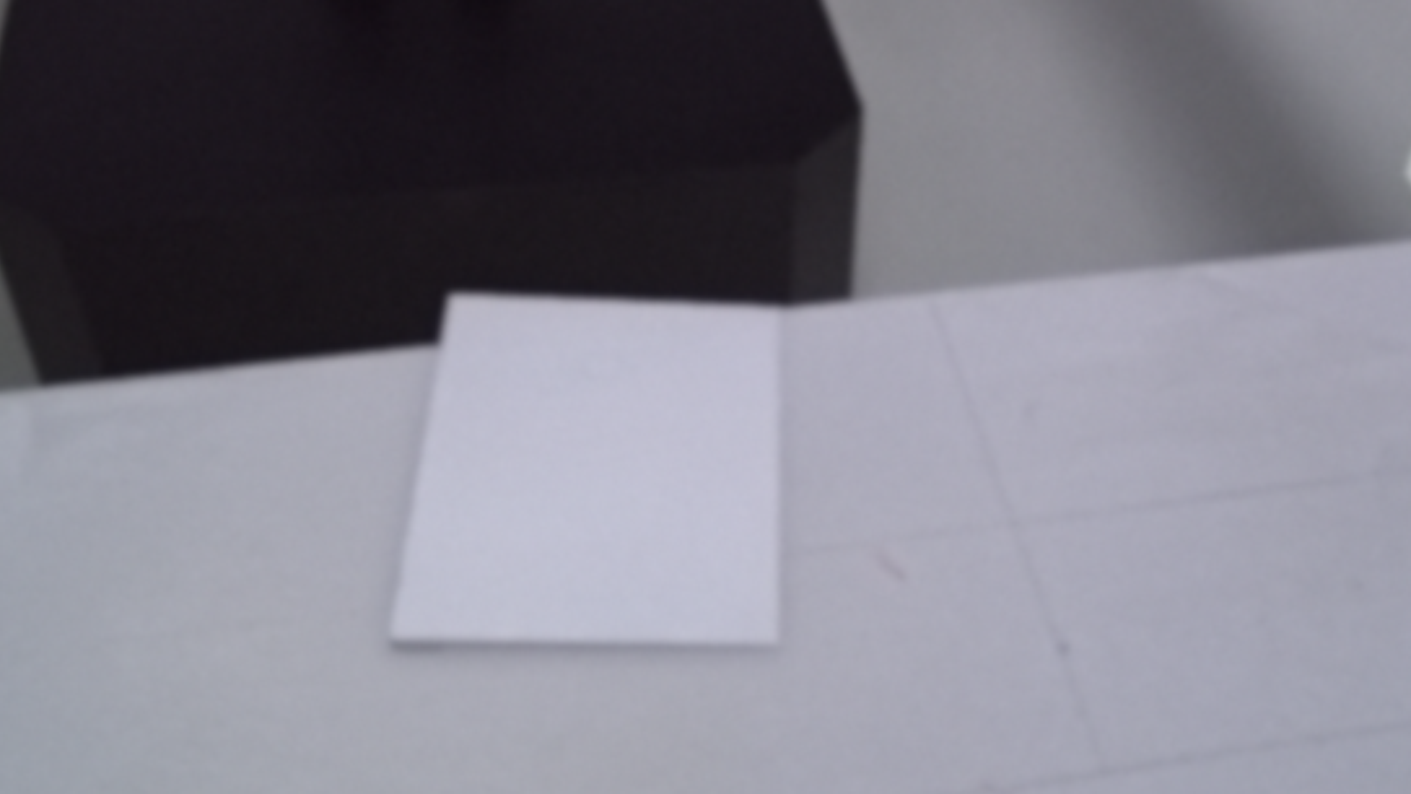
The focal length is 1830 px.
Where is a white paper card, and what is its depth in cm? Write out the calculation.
Position in the image: (623, 494)
Opposite edges: (417, 471), (777, 475)
Size in pixels = √((777 - 417)² + (475 - 471)²) = 360 px
Actual size ≈ 10.7 cm
Distance from the camera = focal length · actual size / size in pixels = 1830 · 10.7 / 360 = 54.4 cm
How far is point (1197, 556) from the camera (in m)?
0.54
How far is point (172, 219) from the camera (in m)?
1.19
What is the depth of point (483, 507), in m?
0.54
